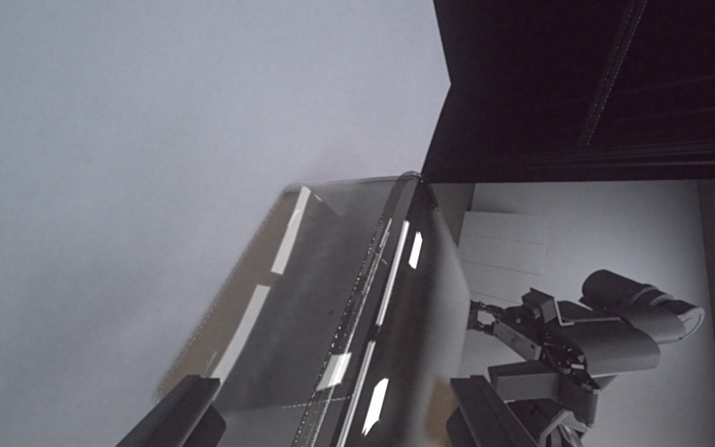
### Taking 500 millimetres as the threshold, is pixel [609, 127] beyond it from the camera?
Yes

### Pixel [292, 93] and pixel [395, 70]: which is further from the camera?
Pixel [395, 70]

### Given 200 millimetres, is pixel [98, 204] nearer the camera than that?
Yes

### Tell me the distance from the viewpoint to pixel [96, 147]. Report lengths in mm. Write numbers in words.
Eighty-nine millimetres

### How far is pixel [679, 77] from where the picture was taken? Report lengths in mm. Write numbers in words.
Eight hundred sixty-two millimetres

